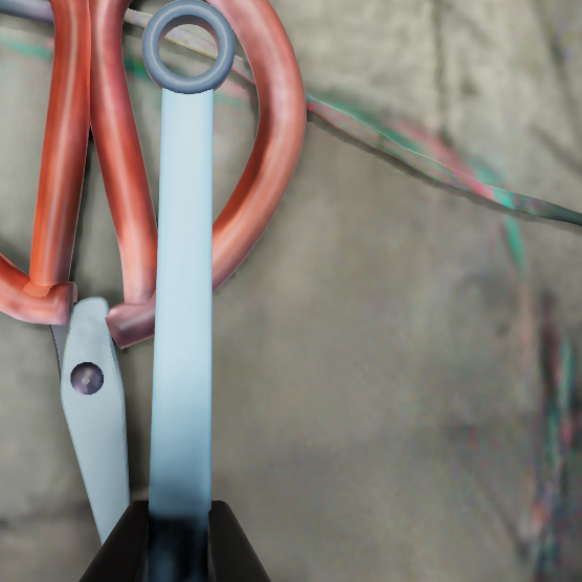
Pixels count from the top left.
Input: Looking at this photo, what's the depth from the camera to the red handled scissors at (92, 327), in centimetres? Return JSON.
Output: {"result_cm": 16.4}
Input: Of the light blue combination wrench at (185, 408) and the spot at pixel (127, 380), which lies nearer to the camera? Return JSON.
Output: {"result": "light blue combination wrench at (185, 408)"}
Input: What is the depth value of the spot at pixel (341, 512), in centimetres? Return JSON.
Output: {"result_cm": 19.5}
